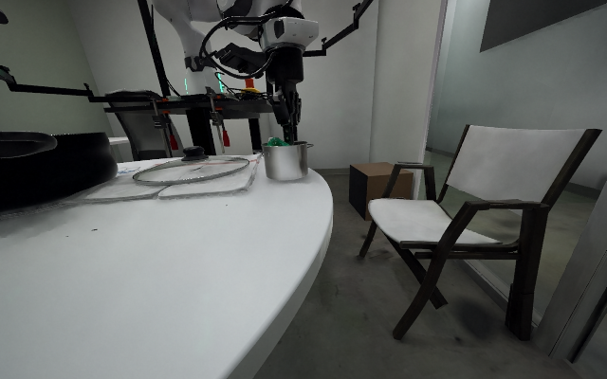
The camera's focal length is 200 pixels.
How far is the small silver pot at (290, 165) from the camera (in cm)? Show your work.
Actual size ~ 6.4 cm
Edges: (283, 145), (283, 179)
Size in the image = 179 - 145 = 34 px
Depth = focal length * actual size / size in the image = 200 * 6.4 / 34 = 37.6 cm
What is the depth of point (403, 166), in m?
1.062
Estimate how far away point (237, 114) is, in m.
1.045
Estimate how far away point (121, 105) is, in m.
1.440
